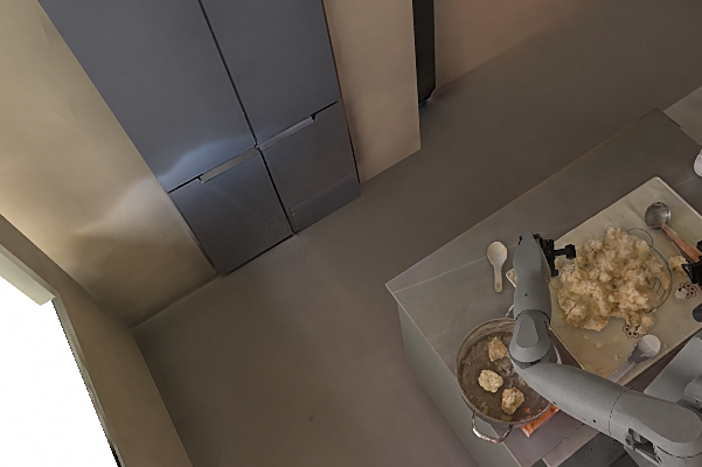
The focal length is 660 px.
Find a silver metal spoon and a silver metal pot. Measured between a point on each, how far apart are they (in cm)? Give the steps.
Silver metal spoon: at (644, 348), depth ≈ 206.5 cm
Silver metal pot: at (466, 364), depth ≈ 207.2 cm
Offset in the image plane ≈ 55.9 cm
Depth offset = 207.2 - 206.5 = 0.7 cm
Total distance = √(offset in the image plane² + depth offset²) = √(55.9² + 0.7²) = 55.9 cm
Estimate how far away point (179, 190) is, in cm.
269.2
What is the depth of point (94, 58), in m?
2.047
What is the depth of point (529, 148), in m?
3.675
